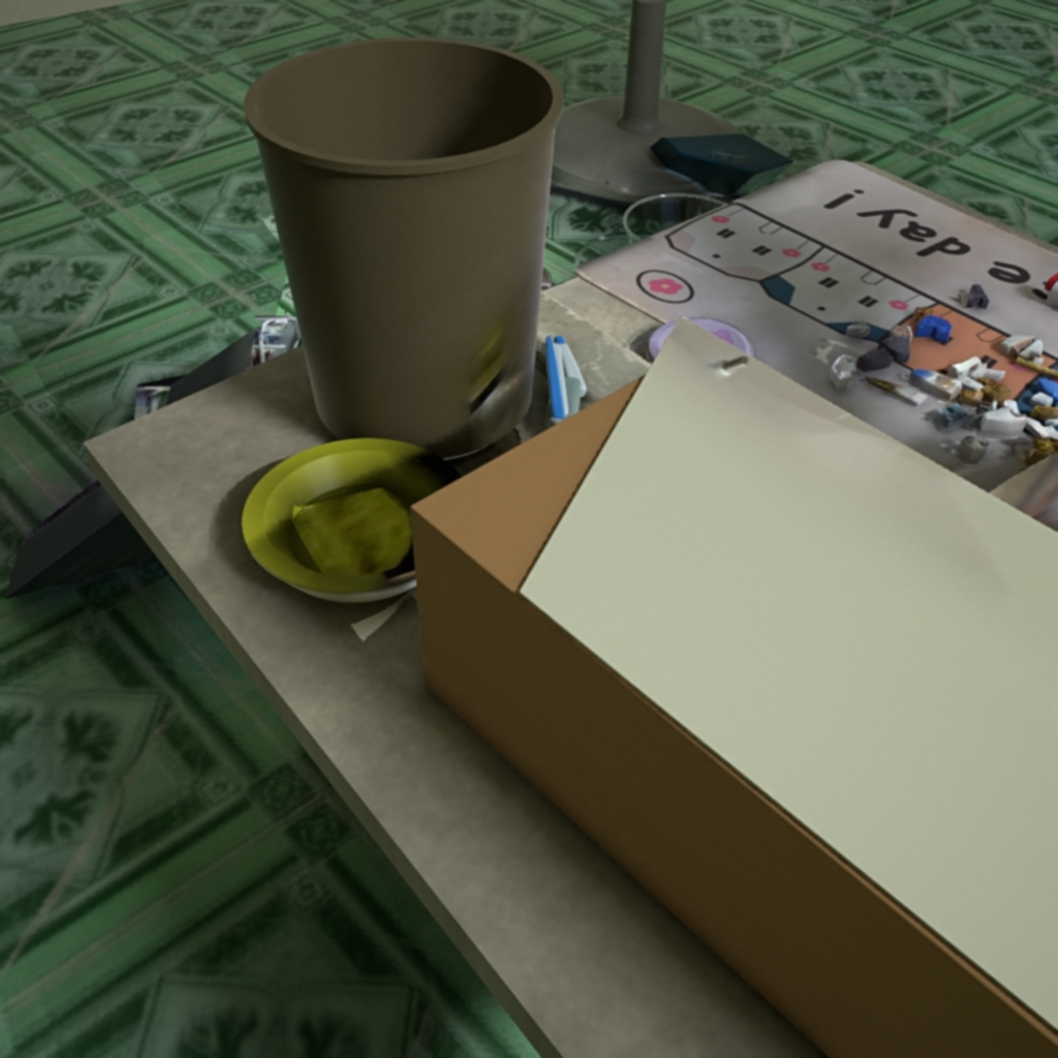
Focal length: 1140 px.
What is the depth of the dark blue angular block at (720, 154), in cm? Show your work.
True size ≈ 6.9 cm
Opposite edges: (704, 186), (733, 133)
Size in the image = √((733 - 704)² + (186 - 133)²) = 60 px
Depth = focal length · true size / size in the image = 1140 · 6.9 / 60 = 131.1 cm
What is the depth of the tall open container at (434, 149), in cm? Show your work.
True size ≈ 20.6 cm
Opposite edges: (367, 437), (410, 37)
Size in the image = √((410 - 367)² + (437 - 37)²) = 402 px
Depth = focal length · true size / size in the image = 1140 · 20.6 / 402 = 58.4 cm
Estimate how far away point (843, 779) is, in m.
0.35
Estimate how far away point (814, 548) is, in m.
0.42
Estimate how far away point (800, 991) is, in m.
0.38
